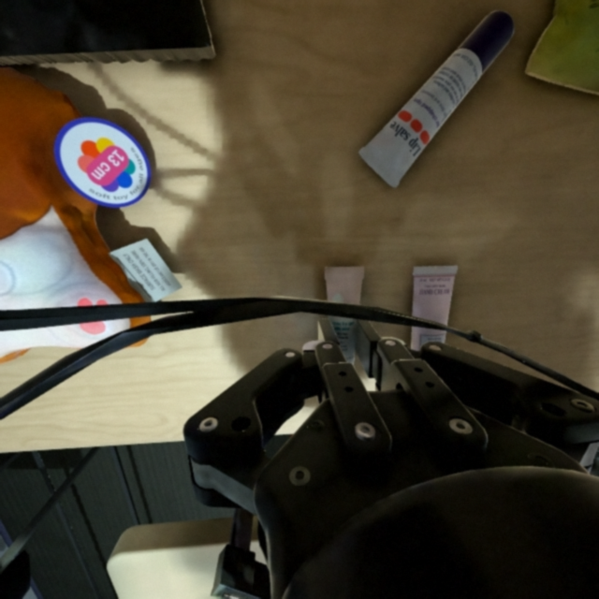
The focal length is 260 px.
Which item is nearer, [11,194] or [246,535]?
[11,194]

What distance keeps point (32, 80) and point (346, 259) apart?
163mm

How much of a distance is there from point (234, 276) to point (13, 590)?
1176 mm

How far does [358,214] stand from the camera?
0.527ft

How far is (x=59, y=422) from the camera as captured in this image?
0.639ft

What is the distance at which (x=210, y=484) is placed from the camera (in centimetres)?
7.8

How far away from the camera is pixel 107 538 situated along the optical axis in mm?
1308

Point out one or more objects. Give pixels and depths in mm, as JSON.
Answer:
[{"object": "pink tube", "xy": [425, 286], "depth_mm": 170}, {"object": "white tube", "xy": [409, 124], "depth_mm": 136}]

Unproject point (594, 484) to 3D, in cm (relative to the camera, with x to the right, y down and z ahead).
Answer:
(4.0, 2.5, 3.6)

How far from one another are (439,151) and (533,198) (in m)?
0.069

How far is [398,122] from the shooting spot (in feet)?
0.452

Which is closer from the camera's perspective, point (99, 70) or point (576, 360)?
point (99, 70)

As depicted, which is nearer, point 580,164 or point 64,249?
point 64,249

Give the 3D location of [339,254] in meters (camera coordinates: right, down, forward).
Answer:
(0.025, -0.029, 0.167)

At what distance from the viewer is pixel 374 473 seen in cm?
6.5

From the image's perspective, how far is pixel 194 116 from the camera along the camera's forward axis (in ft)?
0.462

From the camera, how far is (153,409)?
0.196 meters

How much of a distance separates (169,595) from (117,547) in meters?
0.075
